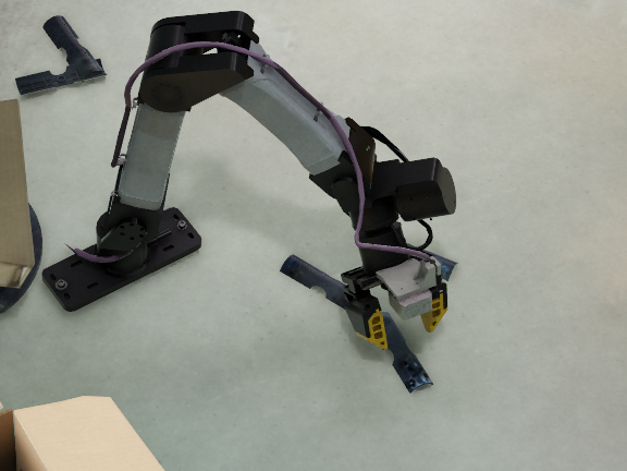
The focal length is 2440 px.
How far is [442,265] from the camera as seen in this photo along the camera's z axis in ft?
10.079

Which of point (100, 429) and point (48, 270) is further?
point (48, 270)

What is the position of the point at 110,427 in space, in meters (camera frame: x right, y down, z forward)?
(-0.232, 0.220, 2.790)

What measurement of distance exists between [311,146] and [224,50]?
15.7cm

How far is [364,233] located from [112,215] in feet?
0.997

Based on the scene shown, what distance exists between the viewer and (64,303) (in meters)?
3.004

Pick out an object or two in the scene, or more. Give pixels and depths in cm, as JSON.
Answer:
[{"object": "housing", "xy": [403, 357], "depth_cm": 298.0}, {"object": "housings", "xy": [62, 37], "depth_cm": 328.6}]

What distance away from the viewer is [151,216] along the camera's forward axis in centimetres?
293.2

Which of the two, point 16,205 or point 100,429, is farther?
point 16,205

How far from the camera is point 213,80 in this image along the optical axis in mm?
2713

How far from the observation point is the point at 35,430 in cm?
274.0

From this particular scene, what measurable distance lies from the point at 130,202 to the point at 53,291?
0.177 metres

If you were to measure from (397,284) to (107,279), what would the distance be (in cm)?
38.9

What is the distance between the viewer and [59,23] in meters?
3.302

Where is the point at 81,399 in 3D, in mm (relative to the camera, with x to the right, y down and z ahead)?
(-268, 189, 2810)

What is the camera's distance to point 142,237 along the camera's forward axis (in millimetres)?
2954

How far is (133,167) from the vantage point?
2882mm
